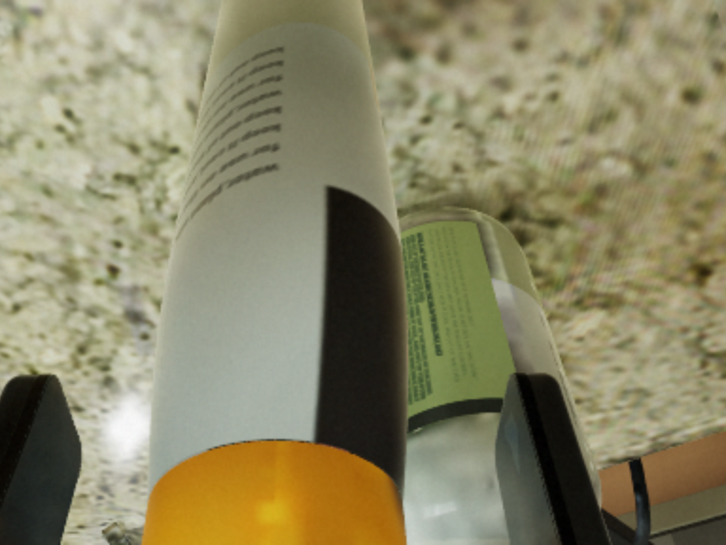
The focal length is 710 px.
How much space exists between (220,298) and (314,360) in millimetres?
17

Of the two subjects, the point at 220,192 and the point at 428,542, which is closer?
the point at 220,192

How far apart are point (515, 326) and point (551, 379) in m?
0.124

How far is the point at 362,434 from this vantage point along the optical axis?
88 millimetres

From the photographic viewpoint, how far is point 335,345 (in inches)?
3.63

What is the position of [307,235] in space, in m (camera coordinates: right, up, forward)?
(-0.008, 0.005, 0.102)

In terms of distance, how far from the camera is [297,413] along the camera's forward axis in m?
0.085

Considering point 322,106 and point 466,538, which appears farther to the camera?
point 466,538

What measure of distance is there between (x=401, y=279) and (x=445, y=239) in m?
0.140

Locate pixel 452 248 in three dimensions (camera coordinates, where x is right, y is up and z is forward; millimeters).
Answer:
(31, 8, 246)

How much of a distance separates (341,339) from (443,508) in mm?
110

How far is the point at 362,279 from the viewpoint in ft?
0.331

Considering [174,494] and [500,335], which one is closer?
[174,494]

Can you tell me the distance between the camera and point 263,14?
160mm

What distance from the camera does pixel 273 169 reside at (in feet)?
0.370

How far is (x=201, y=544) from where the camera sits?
0.247 feet

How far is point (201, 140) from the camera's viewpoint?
0.453 feet
